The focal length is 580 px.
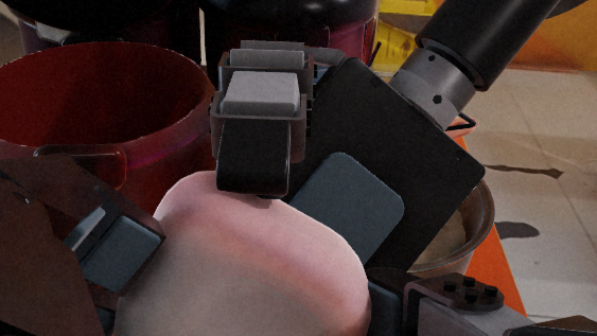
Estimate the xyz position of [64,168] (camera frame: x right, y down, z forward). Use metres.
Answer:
(-0.066, 0.000, 0.161)

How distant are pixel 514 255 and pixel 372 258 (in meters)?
1.814

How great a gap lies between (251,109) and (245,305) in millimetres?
73

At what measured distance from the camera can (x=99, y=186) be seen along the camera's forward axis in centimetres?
17.7

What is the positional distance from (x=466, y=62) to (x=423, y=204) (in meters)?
0.080

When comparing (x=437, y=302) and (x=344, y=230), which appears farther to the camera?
(x=344, y=230)

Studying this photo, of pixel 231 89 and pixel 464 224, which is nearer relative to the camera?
pixel 231 89

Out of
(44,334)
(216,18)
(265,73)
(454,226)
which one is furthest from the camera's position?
(216,18)

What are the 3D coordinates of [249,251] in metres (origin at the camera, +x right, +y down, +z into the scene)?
(-0.015, 0.026, 0.178)

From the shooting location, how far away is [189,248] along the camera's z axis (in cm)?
17.8

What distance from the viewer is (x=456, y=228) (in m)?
0.608

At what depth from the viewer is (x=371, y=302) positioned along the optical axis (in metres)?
0.189

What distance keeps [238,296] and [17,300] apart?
103 millimetres

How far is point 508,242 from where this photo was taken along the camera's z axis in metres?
2.032

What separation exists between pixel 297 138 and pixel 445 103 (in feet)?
0.420

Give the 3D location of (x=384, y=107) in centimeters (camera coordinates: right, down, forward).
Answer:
(4.6, -3.2, 30.7)

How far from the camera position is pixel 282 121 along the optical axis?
20.5 centimetres

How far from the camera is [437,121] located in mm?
311

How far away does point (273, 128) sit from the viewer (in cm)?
20.2

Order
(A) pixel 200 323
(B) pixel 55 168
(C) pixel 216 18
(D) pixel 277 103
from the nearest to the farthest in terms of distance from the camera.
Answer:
(B) pixel 55 168 → (A) pixel 200 323 → (D) pixel 277 103 → (C) pixel 216 18

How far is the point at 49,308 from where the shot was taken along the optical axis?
0.085 m

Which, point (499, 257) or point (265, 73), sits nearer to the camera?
point (265, 73)

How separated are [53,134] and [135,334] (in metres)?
0.606
